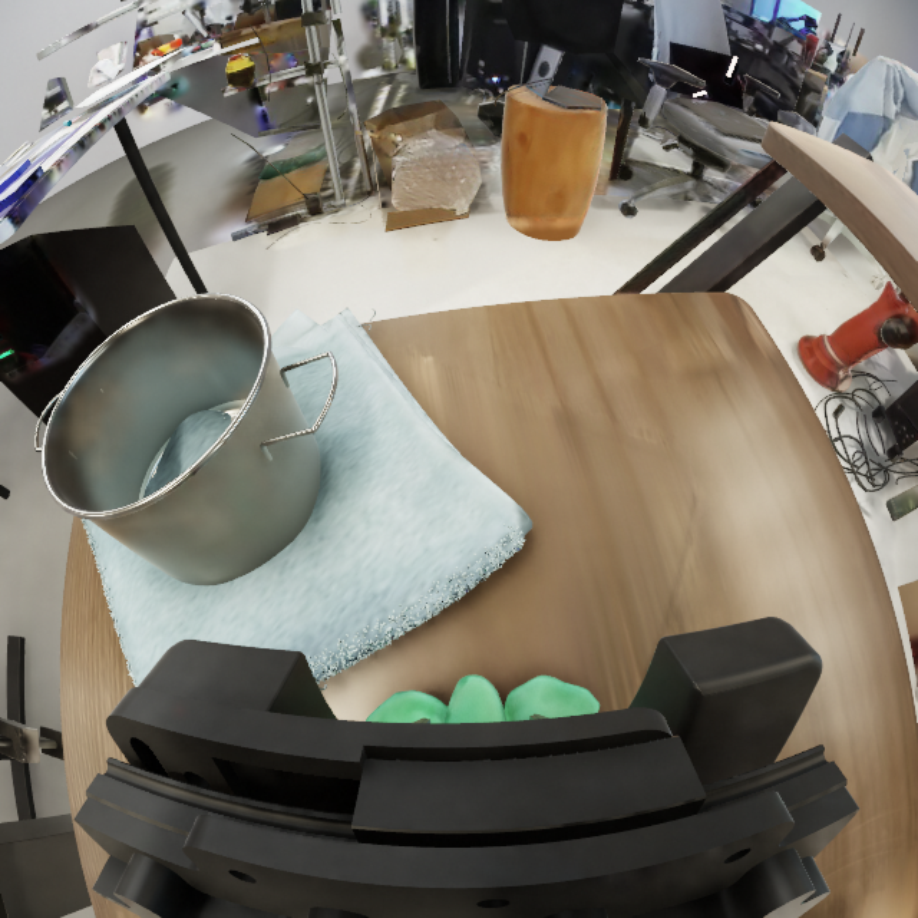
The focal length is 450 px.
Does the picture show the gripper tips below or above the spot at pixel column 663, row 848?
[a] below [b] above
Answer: [b] above
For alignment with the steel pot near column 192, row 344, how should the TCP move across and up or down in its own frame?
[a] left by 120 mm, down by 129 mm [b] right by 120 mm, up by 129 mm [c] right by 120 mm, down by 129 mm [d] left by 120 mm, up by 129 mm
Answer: [d] left by 120 mm, up by 129 mm
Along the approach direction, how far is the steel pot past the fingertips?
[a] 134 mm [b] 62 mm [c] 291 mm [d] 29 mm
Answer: [b] 62 mm
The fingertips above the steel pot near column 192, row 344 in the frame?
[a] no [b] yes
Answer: [a] no
